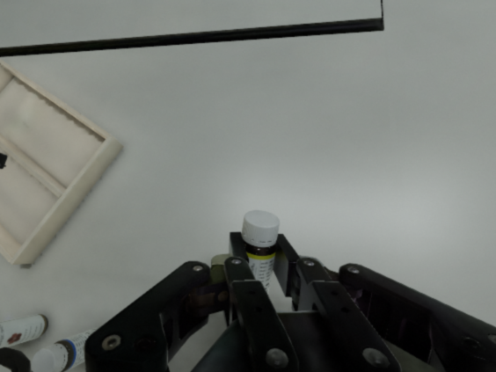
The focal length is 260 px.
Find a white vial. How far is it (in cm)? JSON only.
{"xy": [18, 332], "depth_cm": 25.1}
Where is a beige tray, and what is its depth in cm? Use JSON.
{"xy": [47, 136], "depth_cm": 36.2}
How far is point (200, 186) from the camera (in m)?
0.298
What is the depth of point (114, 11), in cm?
40.8
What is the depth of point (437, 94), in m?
0.275
